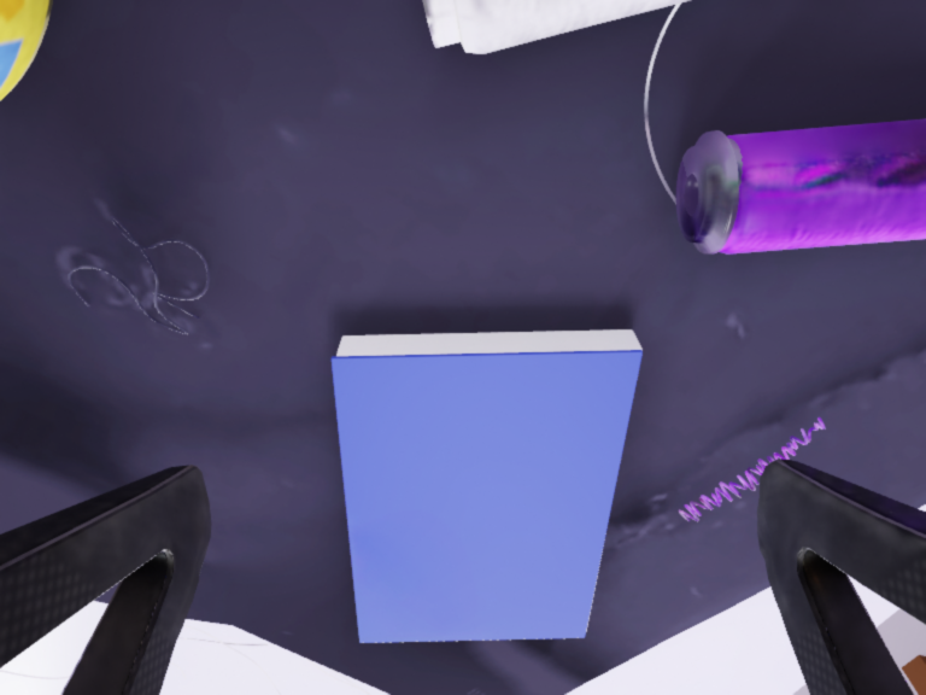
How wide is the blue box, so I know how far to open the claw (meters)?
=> 0.062
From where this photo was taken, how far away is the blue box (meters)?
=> 0.143
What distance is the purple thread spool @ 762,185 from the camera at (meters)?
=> 0.097
